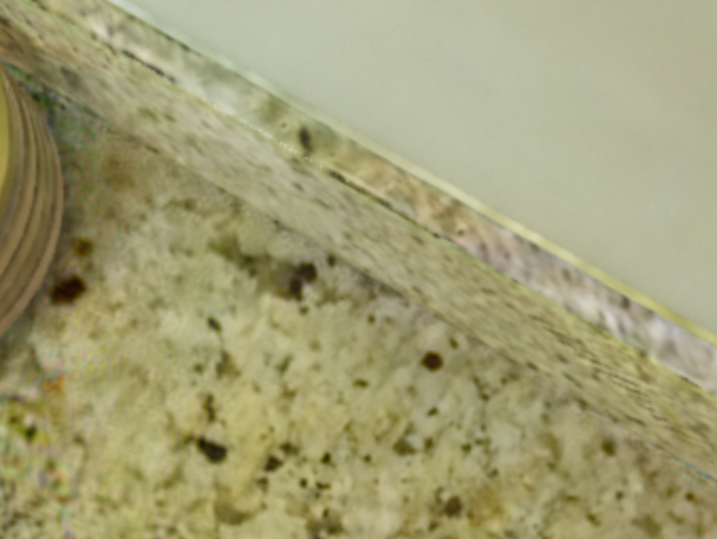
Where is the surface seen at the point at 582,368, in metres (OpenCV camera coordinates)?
(0.097, 0.043, 0.941)

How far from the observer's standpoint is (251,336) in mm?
1007

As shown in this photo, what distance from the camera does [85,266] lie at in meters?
1.03

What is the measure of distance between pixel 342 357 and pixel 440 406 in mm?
51

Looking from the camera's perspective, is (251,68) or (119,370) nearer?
(251,68)

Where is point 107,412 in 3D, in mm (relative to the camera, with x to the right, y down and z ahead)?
(-116, 66, 999)

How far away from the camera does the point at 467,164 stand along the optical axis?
0.88 meters

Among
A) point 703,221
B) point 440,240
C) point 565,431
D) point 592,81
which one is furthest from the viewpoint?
point 565,431

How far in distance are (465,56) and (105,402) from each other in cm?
30.0

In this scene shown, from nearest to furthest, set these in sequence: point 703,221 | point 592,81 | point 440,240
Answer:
point 592,81, point 703,221, point 440,240

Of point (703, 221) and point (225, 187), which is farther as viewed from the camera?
point (225, 187)

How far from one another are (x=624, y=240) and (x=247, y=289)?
229 mm

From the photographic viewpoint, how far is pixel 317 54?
2.879ft

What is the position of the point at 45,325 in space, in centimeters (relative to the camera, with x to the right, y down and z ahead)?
(-14.7, 2.6, 101.8)

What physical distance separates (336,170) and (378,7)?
0.14 m

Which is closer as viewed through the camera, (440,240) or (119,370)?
(440,240)

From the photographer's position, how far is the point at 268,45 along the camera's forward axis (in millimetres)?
904

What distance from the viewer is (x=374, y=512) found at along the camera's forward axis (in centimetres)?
96.9

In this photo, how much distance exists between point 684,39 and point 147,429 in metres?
0.41

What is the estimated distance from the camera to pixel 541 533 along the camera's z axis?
959 millimetres

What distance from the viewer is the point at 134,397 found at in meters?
1.00

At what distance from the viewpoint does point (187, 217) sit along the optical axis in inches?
40.66

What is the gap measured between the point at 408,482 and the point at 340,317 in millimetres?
86
